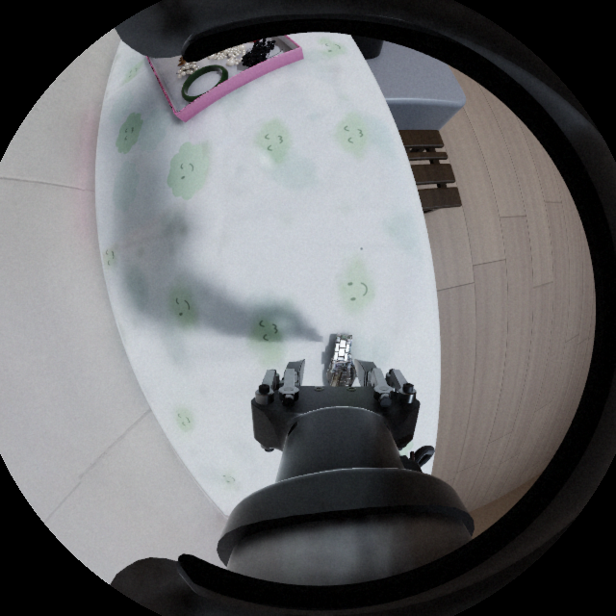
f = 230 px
Prompt: Which one is more in the foreground, pixel (460, 449) or pixel (238, 143)?
(A) pixel (238, 143) (B) pixel (460, 449)
Response: A

Prompt: Give the depth of pixel (165, 141) relative to the camera.
(A) 0.096 metres (B) 0.235 metres (C) 0.150 metres (D) 0.368 metres
Response: B

Prompt: How far away does the green jade bangle at pixel (191, 77) sit from the point where this was shot?
(A) 0.290 metres (B) 0.196 metres
Response: B

Prompt: In terms of distance from the camera, does pixel (105, 473) exceed pixel (326, 469)?
(A) Yes (B) No
Response: A

Prompt: Could you tell me how far apart the green jade bangle at pixel (191, 77) and pixel (105, 473) really are?
(A) 0.228 metres (B) 0.597 metres (C) 0.967 metres (D) 0.369 metres
Response: B

